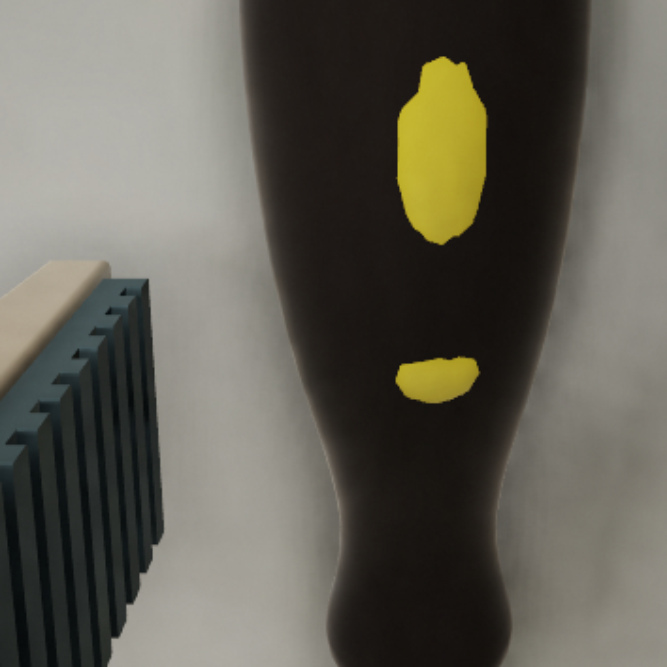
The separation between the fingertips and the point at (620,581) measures 4 centimeters.
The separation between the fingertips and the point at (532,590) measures 4 centimeters.
